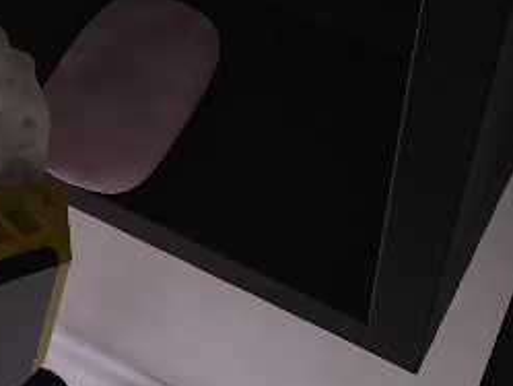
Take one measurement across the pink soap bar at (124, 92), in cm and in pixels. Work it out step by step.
Actual size ~ 4.4 cm
Opposite edges: (66, 53), (181, 130)
Size in the image = sqrt((181 - 66)**2 + (130 - 53)**2) = 138 px
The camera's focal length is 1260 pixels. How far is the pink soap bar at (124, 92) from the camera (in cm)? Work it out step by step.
Distance from the camera = focal length * actual size / size in the image = 1260 * 4.4 / 138 = 40.2 cm
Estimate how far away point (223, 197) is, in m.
0.370
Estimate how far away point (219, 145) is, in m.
0.381
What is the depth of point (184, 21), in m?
0.394
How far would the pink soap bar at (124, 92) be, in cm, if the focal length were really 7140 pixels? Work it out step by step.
Distance from the camera = focal length * actual size / size in the image = 7140 * 4.4 / 138 = 227.7 cm
